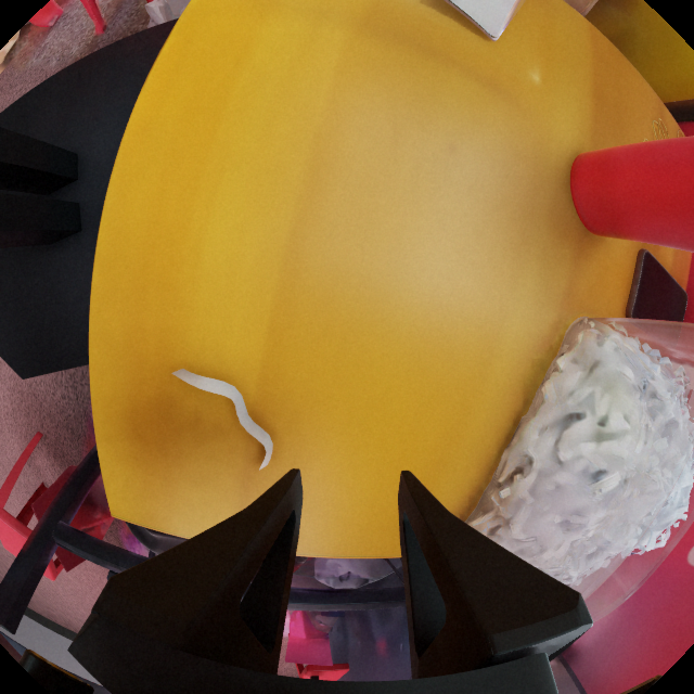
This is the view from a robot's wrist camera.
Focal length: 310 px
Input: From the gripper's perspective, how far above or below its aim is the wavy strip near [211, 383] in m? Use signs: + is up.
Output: 0.004
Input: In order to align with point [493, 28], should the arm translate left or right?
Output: right
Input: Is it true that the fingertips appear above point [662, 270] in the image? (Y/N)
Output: N.
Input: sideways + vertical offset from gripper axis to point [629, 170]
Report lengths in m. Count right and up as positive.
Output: 0.175, 0.146
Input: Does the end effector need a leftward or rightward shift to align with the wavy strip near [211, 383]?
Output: left
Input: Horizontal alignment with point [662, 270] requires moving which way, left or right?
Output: right
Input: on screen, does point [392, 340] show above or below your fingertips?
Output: Above.
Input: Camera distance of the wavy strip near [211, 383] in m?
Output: 0.169
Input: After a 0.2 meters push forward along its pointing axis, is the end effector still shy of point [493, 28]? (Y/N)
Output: N.
